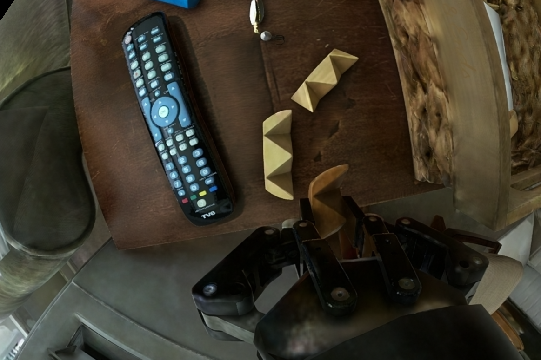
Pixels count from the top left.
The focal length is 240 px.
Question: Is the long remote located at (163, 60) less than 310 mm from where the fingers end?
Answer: yes

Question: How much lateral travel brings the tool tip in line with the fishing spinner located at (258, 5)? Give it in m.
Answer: Roughly 0.051 m to the left.

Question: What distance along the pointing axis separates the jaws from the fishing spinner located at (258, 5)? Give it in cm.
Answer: Still 6.5 cm.

